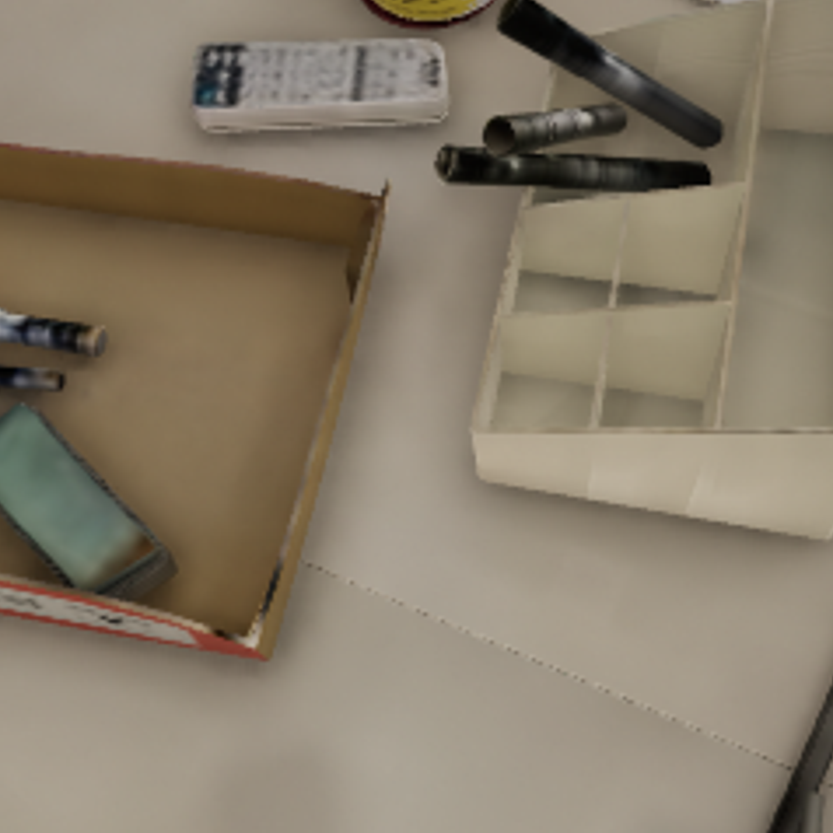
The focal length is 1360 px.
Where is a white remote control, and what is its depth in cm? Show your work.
Pixel: (271, 71)
Opposite edges: (189, 88), (447, 80)
Size in the image = sqrt((447 - 189)**2 + (88 - 80)**2) = 258 px
True size ~ 14.2 cm
Depth = focal length * true size / size in the image = 1360 * 14.2 / 258 = 74.9 cm
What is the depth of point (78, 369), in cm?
70.3
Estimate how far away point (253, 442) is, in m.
0.669
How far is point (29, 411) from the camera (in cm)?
65.9
